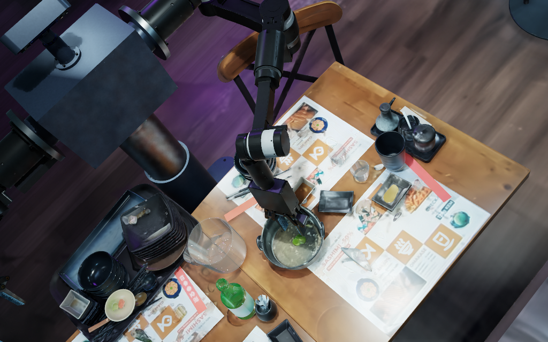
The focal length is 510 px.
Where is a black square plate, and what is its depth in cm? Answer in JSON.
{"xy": [143, 233], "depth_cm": 149.5}
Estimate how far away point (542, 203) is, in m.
2.061
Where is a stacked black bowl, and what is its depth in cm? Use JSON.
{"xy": [93, 271], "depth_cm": 149.7}
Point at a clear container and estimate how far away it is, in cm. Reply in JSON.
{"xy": [222, 240], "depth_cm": 146.3}
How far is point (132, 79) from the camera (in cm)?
125.8
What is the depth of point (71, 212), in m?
2.748
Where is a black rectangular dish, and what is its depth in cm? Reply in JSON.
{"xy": [340, 203], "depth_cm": 144.8}
